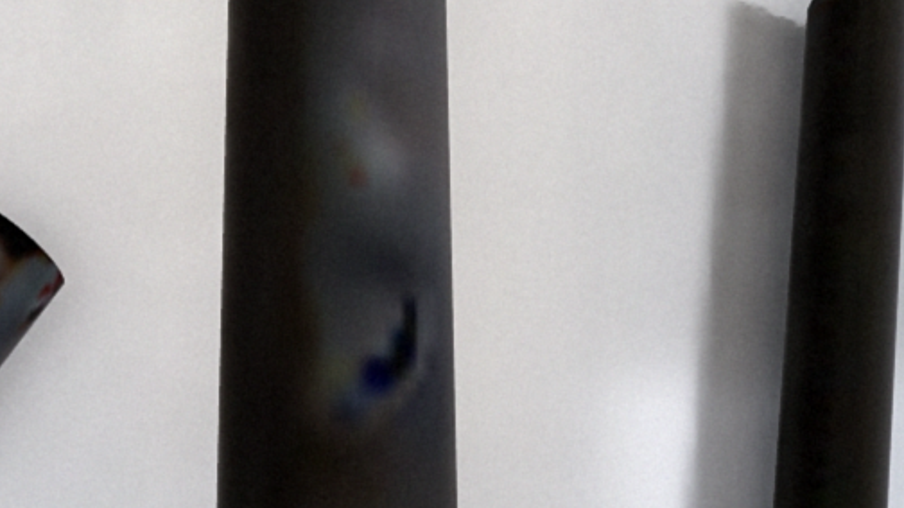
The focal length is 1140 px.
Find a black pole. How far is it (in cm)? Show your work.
Location: (345, 173)
Edge pixels: (221, 303), (453, 303)
Size in pixels = 453 − 221 = 232 px
Real size ≈ 1.9 cm
Depth = focal length × real size ÷ size in pixels = 1140 × 1.9 ÷ 232 = 9.3 cm
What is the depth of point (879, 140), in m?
0.196
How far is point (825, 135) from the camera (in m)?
0.201
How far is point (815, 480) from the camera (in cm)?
18.5
